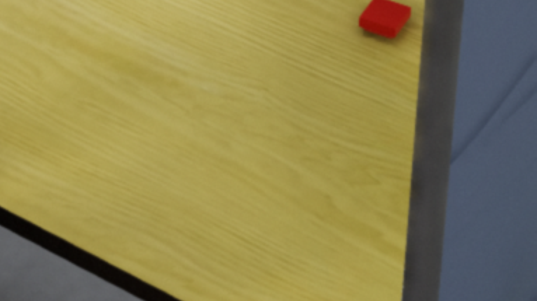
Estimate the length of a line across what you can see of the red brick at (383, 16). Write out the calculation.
Actual size ~ 3.3 cm
Endpoints: (364, 11), (403, 23)
Apparent size = sqrt((403 - 364)**2 + (23 - 11)**2) = 41 px
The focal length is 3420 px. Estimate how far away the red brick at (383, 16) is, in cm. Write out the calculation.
Distance = focal length * actual size / apparent size = 3420 * 3.3 / 41 = 275.3 cm
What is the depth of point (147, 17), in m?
2.785
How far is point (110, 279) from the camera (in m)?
2.558
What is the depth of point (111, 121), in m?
2.682
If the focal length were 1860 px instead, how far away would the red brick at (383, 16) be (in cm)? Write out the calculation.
Distance = focal length * actual size / apparent size = 1860 * 3.3 / 41 = 149.7 cm
